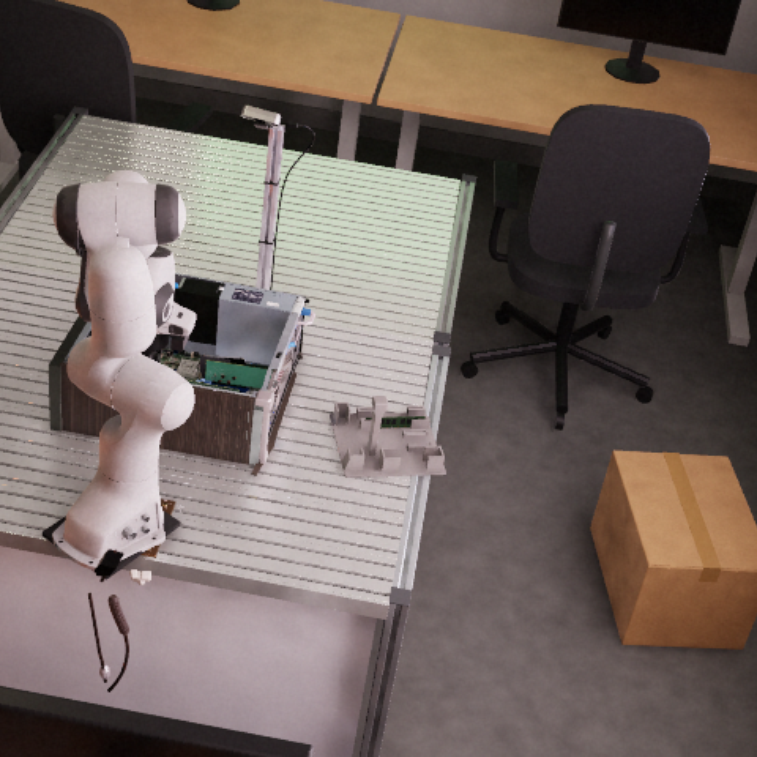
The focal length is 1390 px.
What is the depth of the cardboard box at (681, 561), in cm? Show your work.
Actual size: about 54.4 cm
Edges: (678, 646), (685, 454)
Size in the image = sqrt((685 - 678)^2 + (646 - 454)^2) = 192 px
Depth = focal length * actual size / size in the image = 1390 * 54.4 / 192 = 393.8 cm
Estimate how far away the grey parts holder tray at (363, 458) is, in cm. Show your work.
Actual size: about 22.1 cm
Edges: (334, 437), (433, 435)
Size in the image = sqrt((433 - 334)^2 + (437 - 435)^2) = 99 px
Depth = focal length * actual size / size in the image = 1390 * 22.1 / 99 = 310.3 cm
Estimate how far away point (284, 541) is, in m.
2.72
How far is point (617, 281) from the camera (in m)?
4.30
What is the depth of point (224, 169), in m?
3.90
